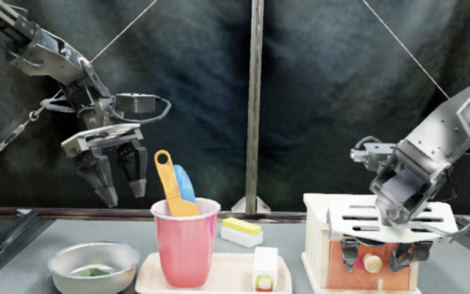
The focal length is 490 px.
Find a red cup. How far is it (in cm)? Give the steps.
Position in the image: (189, 267)
Opposite edges: (157, 245), (214, 242)
Apparent size = sqrt((214 - 157)^2 + (245 - 242)^2) = 57 px
True size ≈ 7.9 cm
Depth = focal length * true size / apparent size = 490 * 7.9 / 57 = 67.9 cm
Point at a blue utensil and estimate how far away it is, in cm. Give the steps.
Position in the image: (180, 175)
Opposite edges: (180, 166), (188, 201)
Apparent size = sqrt((188 - 180)^2 + (201 - 166)^2) = 36 px
True size ≈ 5.6 cm
Depth = focal length * true size / apparent size = 490 * 5.6 / 36 = 76.2 cm
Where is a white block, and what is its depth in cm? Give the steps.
Position in the image: (268, 261)
Opposite edges: (254, 260), (277, 261)
Apparent size = sqrt((277 - 254)^2 + (261 - 260)^2) = 23 px
True size ≈ 3.3 cm
Depth = focal length * true size / apparent size = 490 * 3.3 / 23 = 70.3 cm
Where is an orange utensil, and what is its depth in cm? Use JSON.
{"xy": [189, 207], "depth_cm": 72.9}
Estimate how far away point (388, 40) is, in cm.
98.1
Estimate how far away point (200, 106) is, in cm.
99.0
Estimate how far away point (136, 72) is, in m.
0.974
